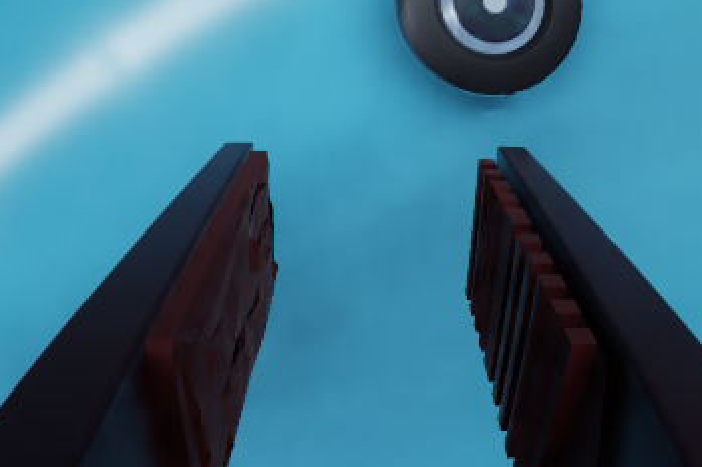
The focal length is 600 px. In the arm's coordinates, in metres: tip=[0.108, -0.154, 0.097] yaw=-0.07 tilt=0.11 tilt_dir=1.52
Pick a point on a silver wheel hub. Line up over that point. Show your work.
Silver wheel hub: at (477, 13)
Going straight down, the gripper lands at: (371, 156)
Gap right in the picture ≈ 0.018 m
Gap up in the picture ≈ 0.029 m
Picture right, in the arm's axes = (cos(yaw), sin(yaw)) = (cos(-0.07), sin(-0.07)) = (0.998, -0.070)
Picture up, in the arm's axes = (-sin(yaw), cos(yaw)) = (0.070, 0.998)
Move = gap right * picture right + gap up * picture up = 0.018 * (0.998, -0.070) + 0.029 * (0.070, 0.998) = (0.020, 0.028) m
Goal = tip + move = (0.108, -0.154) + (0.020, 0.028) = (0.128, -0.126) m
Distance to move = sqrt(0.020^2 + 0.028^2) = 0.034 m
Lined up before moving (within 0.02 m)? 0.034 >= 0.02, so no
